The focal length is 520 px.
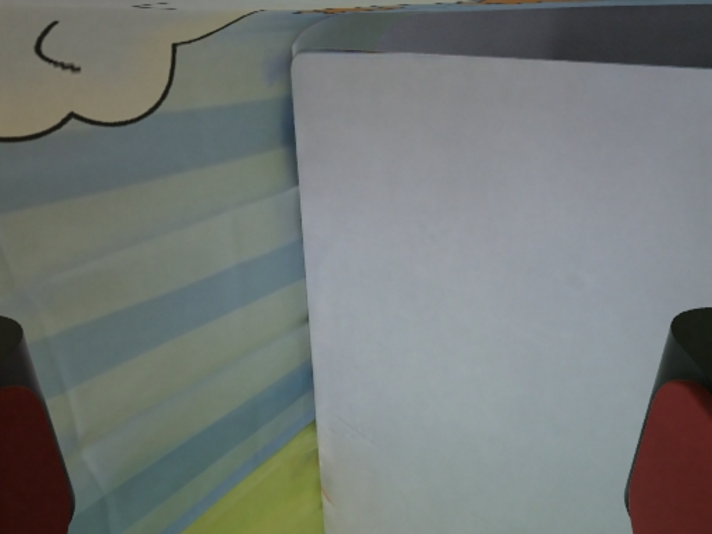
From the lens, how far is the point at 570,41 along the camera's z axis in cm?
109.7

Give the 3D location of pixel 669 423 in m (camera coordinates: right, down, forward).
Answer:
(0.048, 0.024, 0.080)

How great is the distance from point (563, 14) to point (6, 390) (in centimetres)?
124.6

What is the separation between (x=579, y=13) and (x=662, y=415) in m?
1.199

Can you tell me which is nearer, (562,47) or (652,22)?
(652,22)

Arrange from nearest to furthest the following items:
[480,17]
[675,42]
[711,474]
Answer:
[711,474], [675,42], [480,17]

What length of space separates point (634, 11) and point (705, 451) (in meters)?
1.181

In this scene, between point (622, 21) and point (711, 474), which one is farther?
point (622, 21)

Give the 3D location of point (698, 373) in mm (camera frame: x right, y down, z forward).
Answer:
(50, 16, 76)

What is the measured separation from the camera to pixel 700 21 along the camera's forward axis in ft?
3.132

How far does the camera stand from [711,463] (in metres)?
0.069

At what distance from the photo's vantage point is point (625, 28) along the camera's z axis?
1.030 meters

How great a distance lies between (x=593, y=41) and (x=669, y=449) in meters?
1.190

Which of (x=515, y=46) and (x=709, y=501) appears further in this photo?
(x=515, y=46)

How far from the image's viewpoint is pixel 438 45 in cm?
128.0

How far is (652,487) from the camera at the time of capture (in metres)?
0.084

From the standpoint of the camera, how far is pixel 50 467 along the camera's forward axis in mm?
86

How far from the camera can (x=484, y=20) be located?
3.911ft

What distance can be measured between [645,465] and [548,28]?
1.217 m

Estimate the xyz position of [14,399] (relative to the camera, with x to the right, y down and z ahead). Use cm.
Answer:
(-5.0, 2.0, 7.7)

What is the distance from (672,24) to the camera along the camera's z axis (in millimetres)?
981

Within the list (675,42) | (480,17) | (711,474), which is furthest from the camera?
(480,17)

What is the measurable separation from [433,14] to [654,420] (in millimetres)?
1345
